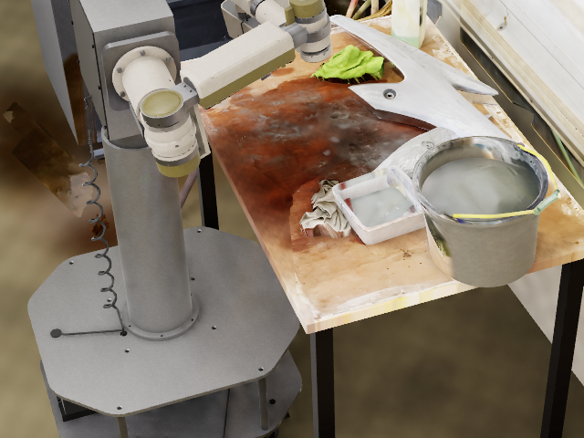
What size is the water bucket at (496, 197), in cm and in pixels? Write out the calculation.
Real size ≈ 33.4 cm
Opposite edges: (471, 136), (511, 282)
Size in pixels = √((511 − 471)² + (282 − 136)²) = 151 px
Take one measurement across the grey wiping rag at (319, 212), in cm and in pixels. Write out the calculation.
Real size ≈ 9.0 cm
Opposite edges: (301, 218), (338, 207)
Size in pixels = √((338 − 301)² + (218 − 207)²) = 39 px
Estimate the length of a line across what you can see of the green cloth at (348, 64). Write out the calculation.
Real size ≈ 17.0 cm
Opposite edges: (320, 64), (384, 64)
Size in pixels = 384 − 320 = 64 px
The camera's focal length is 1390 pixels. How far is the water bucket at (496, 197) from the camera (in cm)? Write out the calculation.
Distance from the camera = focal length × real size / size in pixels = 1390 × 33.4 / 151 = 307.5 cm
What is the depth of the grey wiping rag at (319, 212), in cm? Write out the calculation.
Distance from the camera = focal length × real size / size in pixels = 1390 × 9.0 / 39 = 320.8 cm
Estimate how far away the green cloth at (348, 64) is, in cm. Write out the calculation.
Distance from the camera = focal length × real size / size in pixels = 1390 × 17.0 / 64 = 369.2 cm
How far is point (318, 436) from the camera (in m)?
3.177
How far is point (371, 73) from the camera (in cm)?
349.9
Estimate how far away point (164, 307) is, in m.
3.322
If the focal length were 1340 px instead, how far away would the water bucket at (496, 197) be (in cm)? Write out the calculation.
Distance from the camera = focal length × real size / size in pixels = 1340 × 33.4 / 151 = 296.4 cm
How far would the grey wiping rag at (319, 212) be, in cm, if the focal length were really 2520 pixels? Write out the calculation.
Distance from the camera = focal length × real size / size in pixels = 2520 × 9.0 / 39 = 581.5 cm
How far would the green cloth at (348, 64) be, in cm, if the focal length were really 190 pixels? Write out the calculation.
Distance from the camera = focal length × real size / size in pixels = 190 × 17.0 / 64 = 50.5 cm
